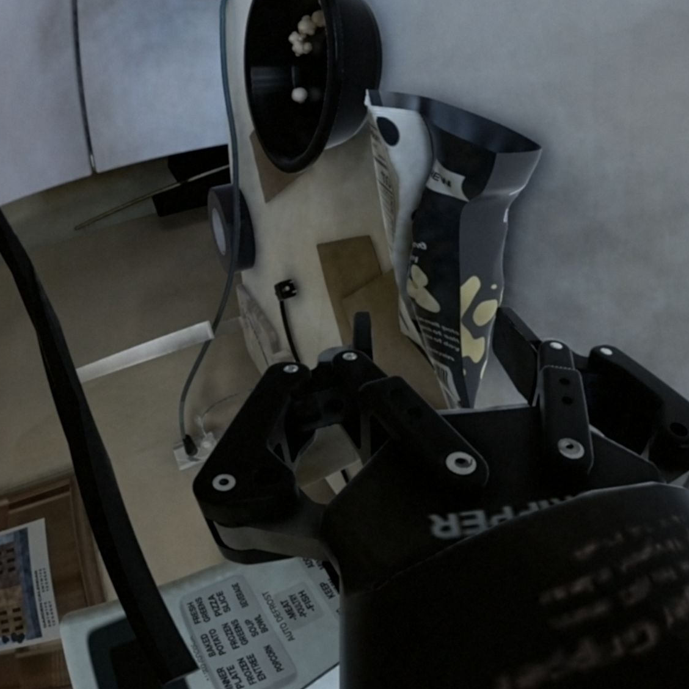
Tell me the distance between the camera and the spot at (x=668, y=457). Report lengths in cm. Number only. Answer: 7.4
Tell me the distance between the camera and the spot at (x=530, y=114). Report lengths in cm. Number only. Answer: 15.1
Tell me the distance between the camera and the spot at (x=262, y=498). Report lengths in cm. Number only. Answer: 7.4
